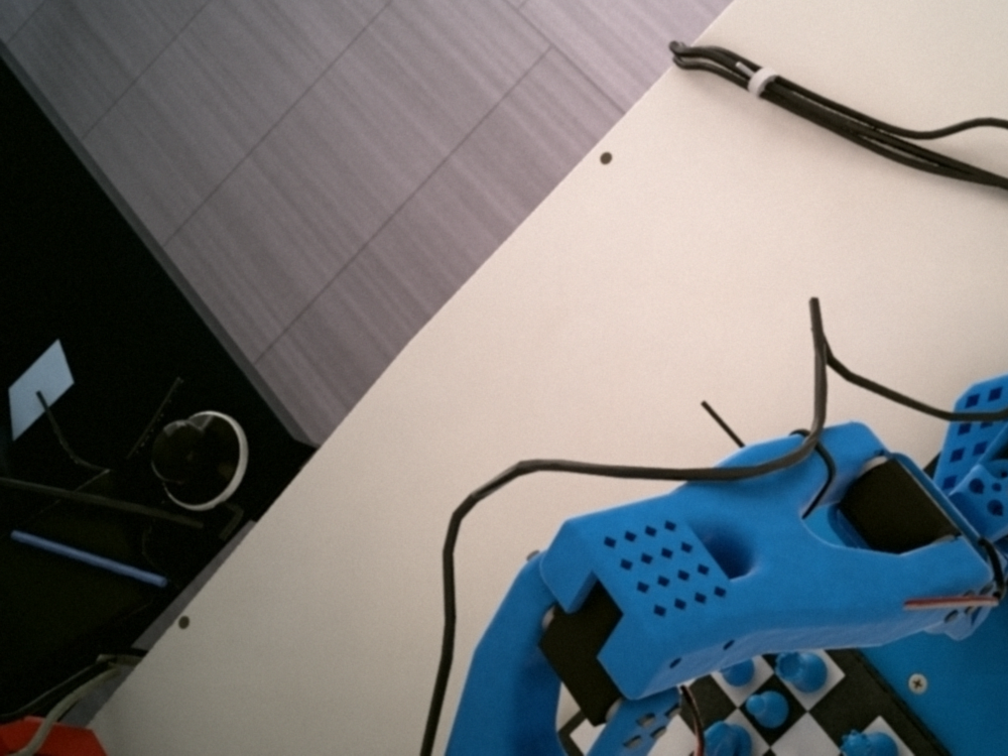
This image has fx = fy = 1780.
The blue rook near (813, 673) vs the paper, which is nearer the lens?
The blue rook.
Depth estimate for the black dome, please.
89.9 centimeters.
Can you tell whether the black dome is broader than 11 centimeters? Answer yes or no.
No.
